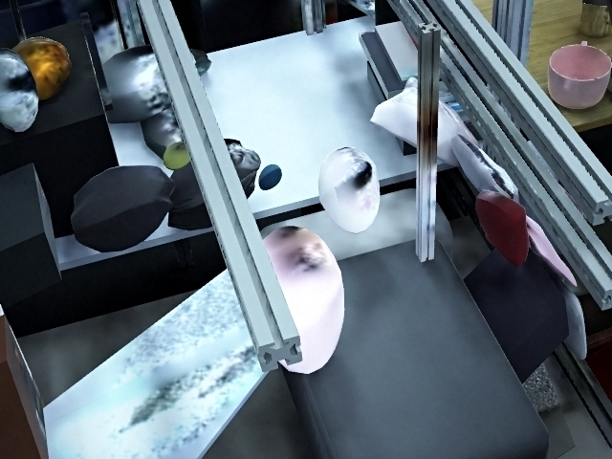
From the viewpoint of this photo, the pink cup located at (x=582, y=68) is two hundred sixteen centimetres away.
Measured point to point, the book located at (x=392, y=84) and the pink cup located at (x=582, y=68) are forty-three centimetres apart.
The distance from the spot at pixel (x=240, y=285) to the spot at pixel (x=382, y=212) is ninety-seven centimetres.
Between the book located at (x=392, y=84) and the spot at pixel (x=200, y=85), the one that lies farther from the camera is the book located at (x=392, y=84).
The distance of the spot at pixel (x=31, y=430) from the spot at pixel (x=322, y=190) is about sixty-three centimetres.
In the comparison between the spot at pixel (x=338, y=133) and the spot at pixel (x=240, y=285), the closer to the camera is the spot at pixel (x=240, y=285).
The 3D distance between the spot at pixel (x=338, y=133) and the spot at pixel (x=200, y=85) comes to ninety-five centimetres.
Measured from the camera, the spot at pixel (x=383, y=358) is one hundred sixty-seven centimetres away.
